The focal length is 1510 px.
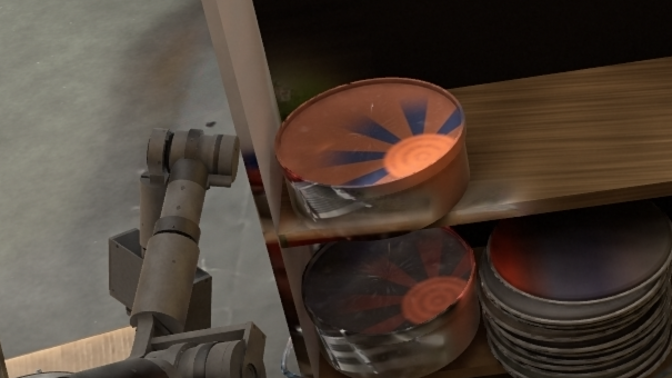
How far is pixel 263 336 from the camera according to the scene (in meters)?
1.586

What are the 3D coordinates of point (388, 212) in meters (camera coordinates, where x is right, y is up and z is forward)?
(0.065, -0.030, 1.877)

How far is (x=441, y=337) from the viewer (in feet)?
6.545

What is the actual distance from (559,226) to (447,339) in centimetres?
21.7

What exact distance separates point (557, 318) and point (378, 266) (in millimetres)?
287

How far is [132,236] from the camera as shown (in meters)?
1.896

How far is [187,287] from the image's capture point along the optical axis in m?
1.665

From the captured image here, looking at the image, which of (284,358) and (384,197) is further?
(284,358)

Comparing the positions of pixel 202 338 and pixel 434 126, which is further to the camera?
pixel 434 126

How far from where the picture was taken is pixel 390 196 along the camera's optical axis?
186.3 cm

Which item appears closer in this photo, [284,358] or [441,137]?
[441,137]

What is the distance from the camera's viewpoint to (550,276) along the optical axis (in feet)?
6.422

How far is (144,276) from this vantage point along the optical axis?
1.663 m

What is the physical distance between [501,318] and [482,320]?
151mm

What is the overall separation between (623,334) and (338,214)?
40.1 centimetres

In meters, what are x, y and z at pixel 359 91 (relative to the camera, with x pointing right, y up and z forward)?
(0.032, 0.132, 2.040)

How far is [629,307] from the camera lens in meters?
1.913
